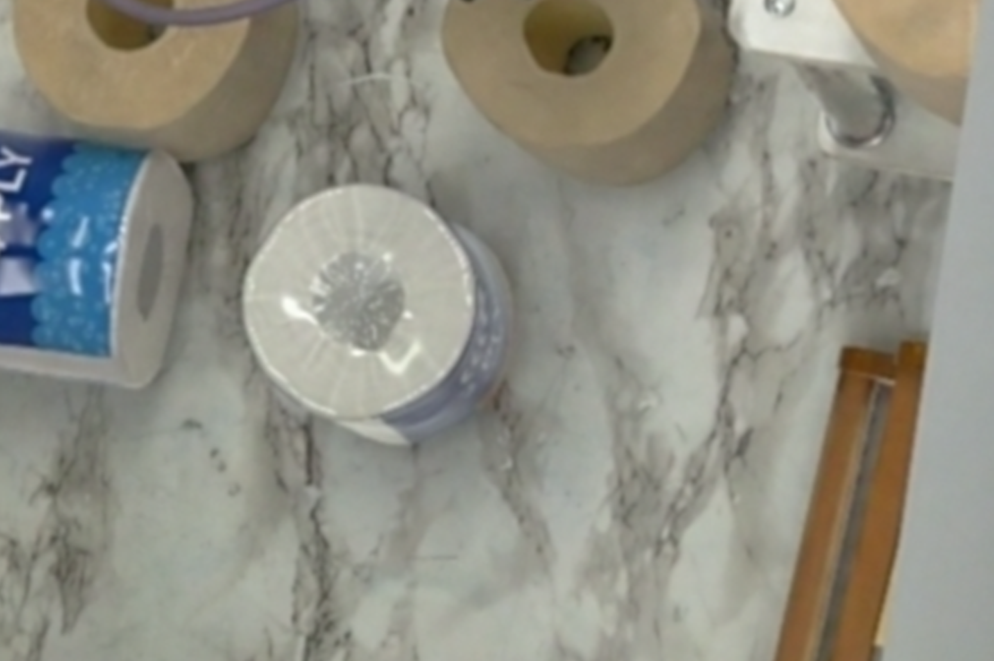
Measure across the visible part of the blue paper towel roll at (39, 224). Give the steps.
True size ≈ 10.9 cm
Endpoints: (18, 373), (52, 135)
Size in pixels = sqrt((52 - 18)^2 + (373 - 135)^2) = 240 px
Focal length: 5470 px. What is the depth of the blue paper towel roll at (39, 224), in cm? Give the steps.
Distance = focal length * true size / size in pixels = 5470 * 10.9 / 240 = 248.4 cm
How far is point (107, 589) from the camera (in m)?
2.52
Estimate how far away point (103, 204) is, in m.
2.45
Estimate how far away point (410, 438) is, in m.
2.49
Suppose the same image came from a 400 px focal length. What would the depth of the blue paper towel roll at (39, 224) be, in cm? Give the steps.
Distance = focal length * true size / size in pixels = 400 * 10.9 / 240 = 18.2 cm
